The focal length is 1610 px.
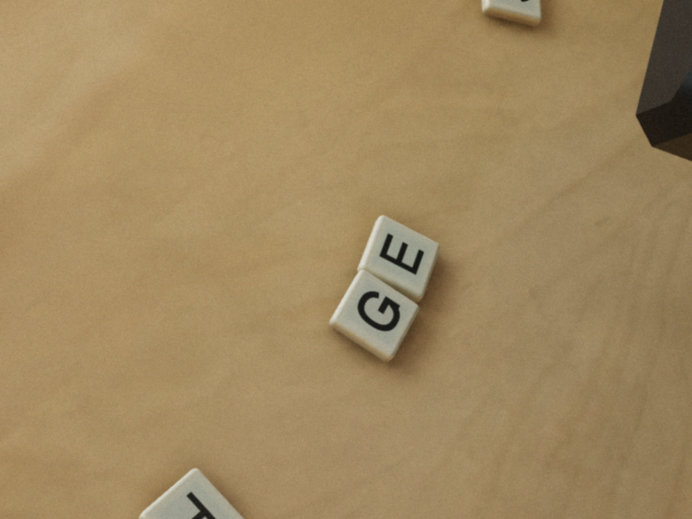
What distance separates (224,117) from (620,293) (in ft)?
0.40

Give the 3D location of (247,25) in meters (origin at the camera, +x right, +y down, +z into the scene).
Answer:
(-0.027, -0.065, 0.447)

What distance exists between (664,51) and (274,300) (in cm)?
11.9

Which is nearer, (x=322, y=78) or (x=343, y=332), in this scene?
(x=343, y=332)

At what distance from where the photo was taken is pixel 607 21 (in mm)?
500

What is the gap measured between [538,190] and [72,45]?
0.448 ft

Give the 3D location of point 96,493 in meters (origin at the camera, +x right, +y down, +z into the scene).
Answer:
(-0.057, 0.054, 0.367)

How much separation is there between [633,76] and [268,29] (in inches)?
4.67

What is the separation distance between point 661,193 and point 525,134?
0.04 meters

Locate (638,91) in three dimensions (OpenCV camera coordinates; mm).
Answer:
(89, -51, 491)

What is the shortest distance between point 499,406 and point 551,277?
46 mm

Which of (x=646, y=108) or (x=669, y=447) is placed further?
(x=669, y=447)

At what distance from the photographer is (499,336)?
0.43 metres

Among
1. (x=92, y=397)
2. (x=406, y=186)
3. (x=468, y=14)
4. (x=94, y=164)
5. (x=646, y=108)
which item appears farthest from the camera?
(x=468, y=14)

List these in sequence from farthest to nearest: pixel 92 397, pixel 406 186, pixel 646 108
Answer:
pixel 406 186, pixel 92 397, pixel 646 108

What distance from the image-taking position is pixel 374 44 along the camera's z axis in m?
0.46

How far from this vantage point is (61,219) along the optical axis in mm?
396

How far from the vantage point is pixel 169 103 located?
42.5cm

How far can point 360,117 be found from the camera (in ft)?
1.46

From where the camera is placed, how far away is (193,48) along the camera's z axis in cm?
43.6

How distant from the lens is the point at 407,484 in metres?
0.40

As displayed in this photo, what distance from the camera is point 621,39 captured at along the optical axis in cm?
49.9

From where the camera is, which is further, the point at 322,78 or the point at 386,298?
the point at 322,78
